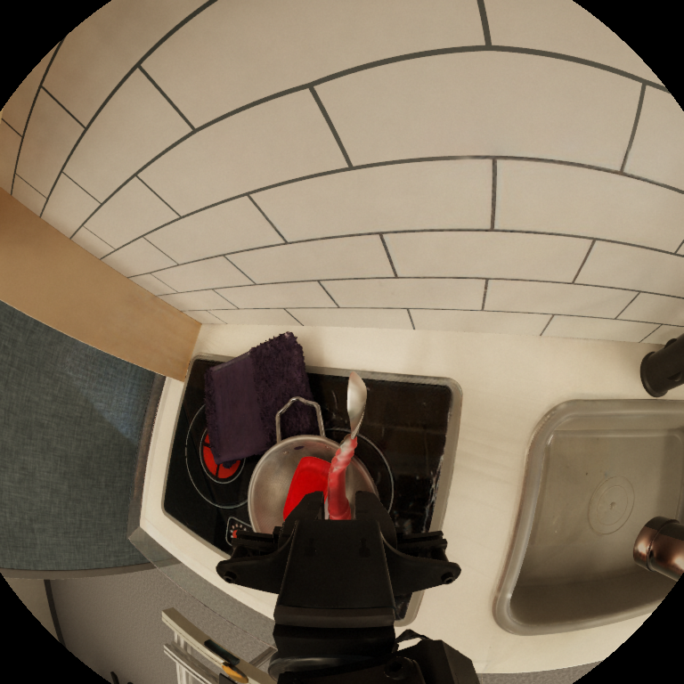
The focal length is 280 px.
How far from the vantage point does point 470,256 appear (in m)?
0.121

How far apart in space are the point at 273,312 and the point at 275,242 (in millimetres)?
102

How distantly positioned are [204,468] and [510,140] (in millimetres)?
313

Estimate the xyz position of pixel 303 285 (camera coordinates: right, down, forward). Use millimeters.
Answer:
(-25, -37, 182)

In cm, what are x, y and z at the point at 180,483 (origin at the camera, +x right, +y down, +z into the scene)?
(-16.9, 14.8, 23.8)

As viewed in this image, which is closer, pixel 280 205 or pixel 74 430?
pixel 280 205

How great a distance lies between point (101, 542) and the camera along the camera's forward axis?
0.234 m

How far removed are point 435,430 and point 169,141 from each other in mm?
218

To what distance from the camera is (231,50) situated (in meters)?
0.046

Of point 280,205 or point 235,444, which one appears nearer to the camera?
point 280,205

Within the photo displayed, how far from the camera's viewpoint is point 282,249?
0.147 metres

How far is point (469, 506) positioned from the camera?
15.5 centimetres

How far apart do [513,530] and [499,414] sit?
8.3 centimetres

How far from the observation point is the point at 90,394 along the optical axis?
26.4 centimetres

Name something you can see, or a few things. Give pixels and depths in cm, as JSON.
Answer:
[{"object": "spoon", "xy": [337, 469], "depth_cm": 15.1}, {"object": "purple folded cloth", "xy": [248, 432], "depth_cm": 20.7}]

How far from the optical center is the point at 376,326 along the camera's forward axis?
0.225 metres

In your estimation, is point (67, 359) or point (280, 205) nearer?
point (280, 205)

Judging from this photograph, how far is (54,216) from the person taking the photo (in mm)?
121
